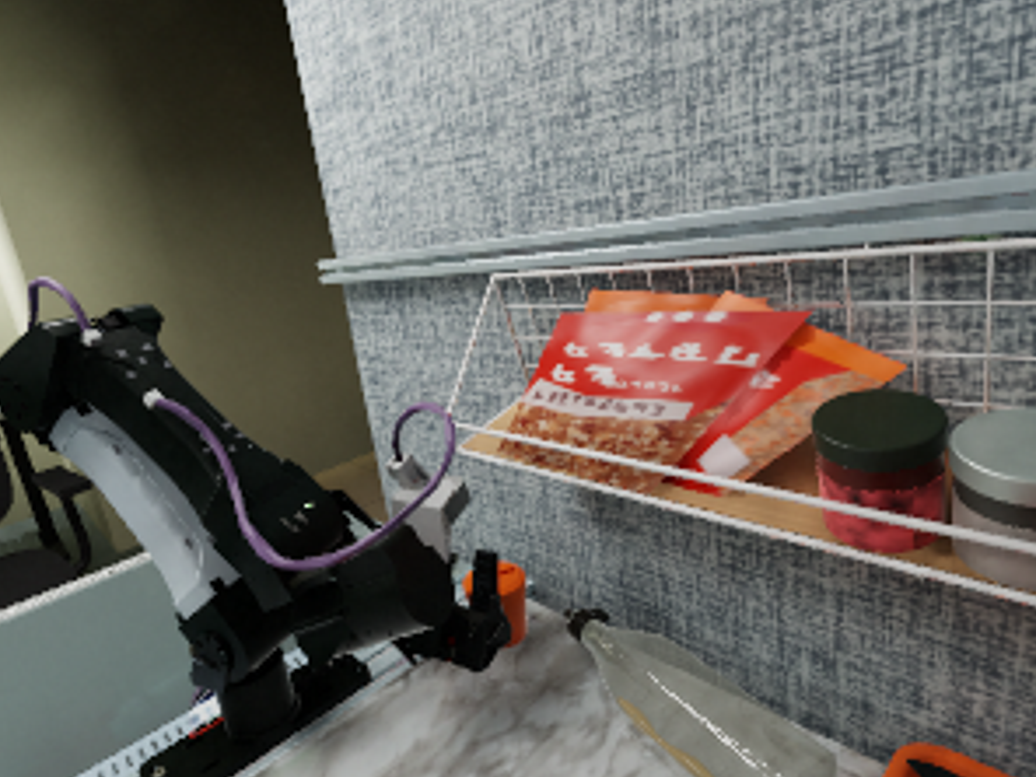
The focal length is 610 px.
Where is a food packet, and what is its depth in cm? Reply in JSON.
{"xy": [726, 442], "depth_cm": 40.3}
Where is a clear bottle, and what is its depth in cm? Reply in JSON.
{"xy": [778, 761], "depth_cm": 38.8}
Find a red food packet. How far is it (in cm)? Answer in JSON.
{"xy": [687, 365], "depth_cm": 42.5}
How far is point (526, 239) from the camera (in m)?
0.550
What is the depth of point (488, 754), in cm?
49.7
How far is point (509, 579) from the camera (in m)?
0.610
